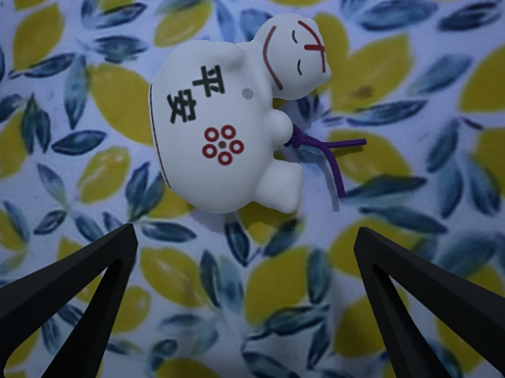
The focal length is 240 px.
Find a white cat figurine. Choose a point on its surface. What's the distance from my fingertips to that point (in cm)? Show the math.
Where the fingertips would meet: pixel (242, 235), depth: about 11.0 cm
White cat figurine: pixel (214, 124), depth: about 12.6 cm
Forward = object depth - fingertip depth = 12.6 - 11.0 = 1.6 cm
Right of the fingertips: about -1.4 cm
Down from the fingertips: about -5.3 cm
Distance = sqrt(forward^2 + right^2 + down^2) = sqrt(1.6^2 + (-1.4)^2 + (-5.3)^2) = 5.7 cm
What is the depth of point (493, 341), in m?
0.050
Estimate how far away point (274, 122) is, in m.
0.136
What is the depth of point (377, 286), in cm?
9.1
